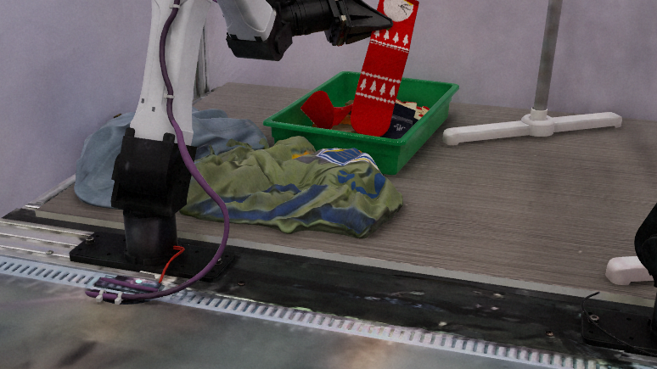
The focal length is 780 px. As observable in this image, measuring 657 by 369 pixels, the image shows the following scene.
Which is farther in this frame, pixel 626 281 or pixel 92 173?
pixel 92 173

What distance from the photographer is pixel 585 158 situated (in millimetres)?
1318

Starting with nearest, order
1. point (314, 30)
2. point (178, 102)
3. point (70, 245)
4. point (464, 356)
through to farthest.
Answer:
point (464, 356), point (178, 102), point (70, 245), point (314, 30)

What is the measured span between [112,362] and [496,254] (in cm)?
49.1

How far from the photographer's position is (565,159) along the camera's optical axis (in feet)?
4.30

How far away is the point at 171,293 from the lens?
2.877ft

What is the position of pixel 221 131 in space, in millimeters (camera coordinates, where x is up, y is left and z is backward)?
(90, 181, -1314)

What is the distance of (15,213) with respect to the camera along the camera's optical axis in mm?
1122

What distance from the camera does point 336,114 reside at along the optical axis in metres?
1.39

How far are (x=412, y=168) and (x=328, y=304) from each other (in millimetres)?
446

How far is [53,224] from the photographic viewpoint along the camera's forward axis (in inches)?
42.92

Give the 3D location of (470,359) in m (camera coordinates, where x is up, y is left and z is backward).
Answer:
(-0.176, -0.144, -0.788)

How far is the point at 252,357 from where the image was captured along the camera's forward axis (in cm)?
78.6

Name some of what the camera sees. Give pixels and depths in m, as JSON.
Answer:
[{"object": "red sock", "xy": [379, 79], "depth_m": 1.267}, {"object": "green garment", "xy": [356, 206], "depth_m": 1.042}]

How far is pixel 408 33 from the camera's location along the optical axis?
1265 mm

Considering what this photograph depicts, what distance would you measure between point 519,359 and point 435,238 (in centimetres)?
27.0

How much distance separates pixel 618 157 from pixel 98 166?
0.85 m

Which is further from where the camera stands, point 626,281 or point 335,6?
point 335,6
